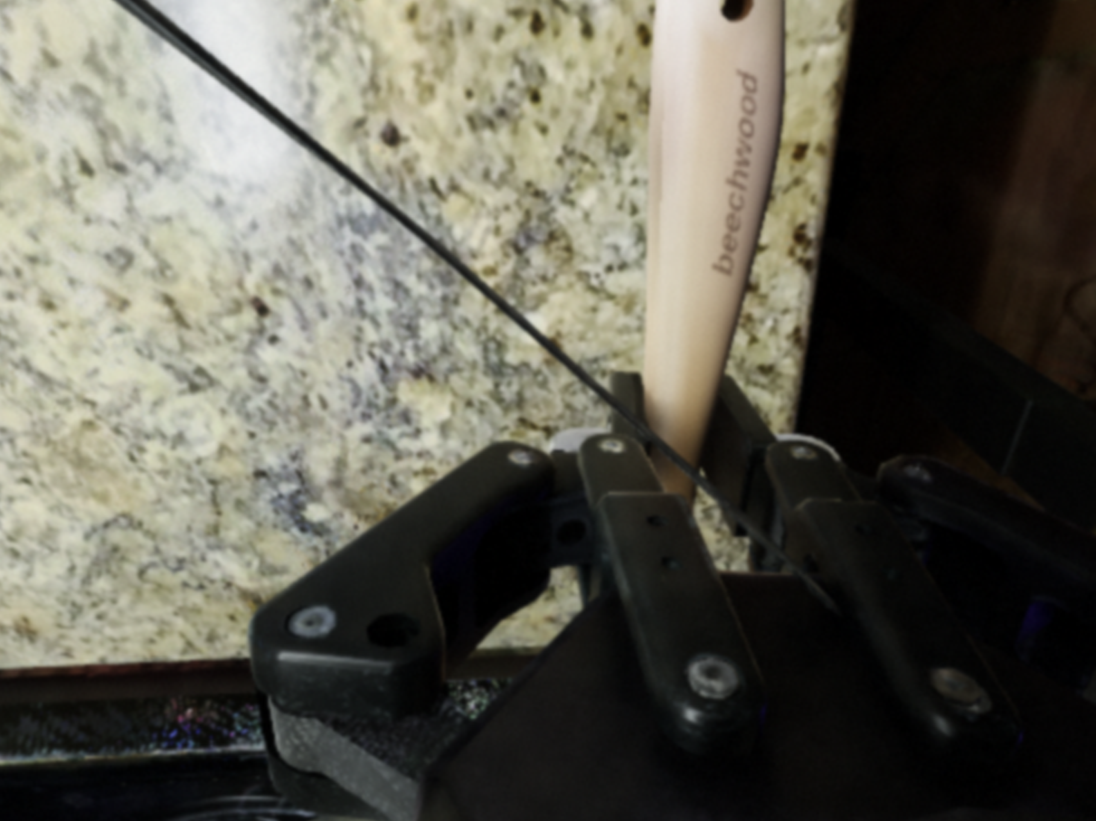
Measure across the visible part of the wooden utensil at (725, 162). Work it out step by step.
Physical span ≈ 2.3 cm
Edge pixels: (649, 159), (775, 165)
Span in pixels = sqrt((775 - 649)^2 + (165 - 159)^2) = 126 px
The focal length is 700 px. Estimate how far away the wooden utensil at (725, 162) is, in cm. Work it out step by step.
Depth = focal length * physical span / span in pixels = 700 * 2.3 / 126 = 12.8 cm
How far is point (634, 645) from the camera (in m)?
0.085
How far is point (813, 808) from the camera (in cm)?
6.6
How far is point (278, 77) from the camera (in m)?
0.282
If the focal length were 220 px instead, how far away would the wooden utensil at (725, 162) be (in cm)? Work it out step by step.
Depth = focal length * physical span / span in pixels = 220 * 2.3 / 126 = 4.0 cm
